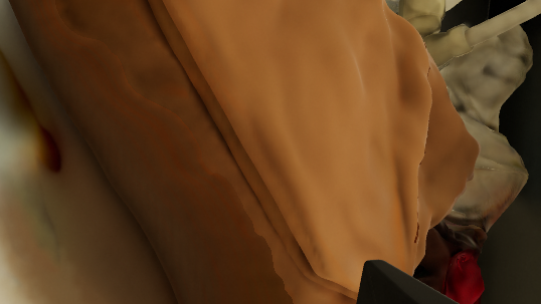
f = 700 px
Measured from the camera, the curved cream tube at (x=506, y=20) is 754 mm away.
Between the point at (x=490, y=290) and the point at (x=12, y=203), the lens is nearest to the point at (x=12, y=203).
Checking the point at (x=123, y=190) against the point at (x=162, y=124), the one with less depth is the point at (x=162, y=124).
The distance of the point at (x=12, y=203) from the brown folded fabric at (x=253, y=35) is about 148 mm.
